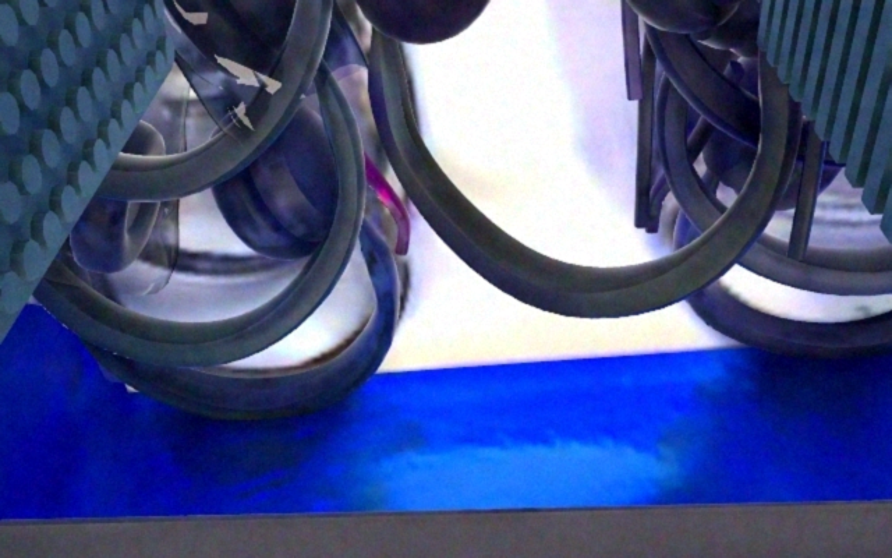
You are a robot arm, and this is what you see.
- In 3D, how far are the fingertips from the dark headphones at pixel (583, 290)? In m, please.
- approx. 0.260 meters
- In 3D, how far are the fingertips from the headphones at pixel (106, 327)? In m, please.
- approx. 0.334 meters
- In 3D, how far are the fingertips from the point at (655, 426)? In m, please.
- approx. 0.370 meters
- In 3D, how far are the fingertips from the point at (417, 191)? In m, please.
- approx. 0.286 meters
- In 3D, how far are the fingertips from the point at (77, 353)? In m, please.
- approx. 0.436 meters
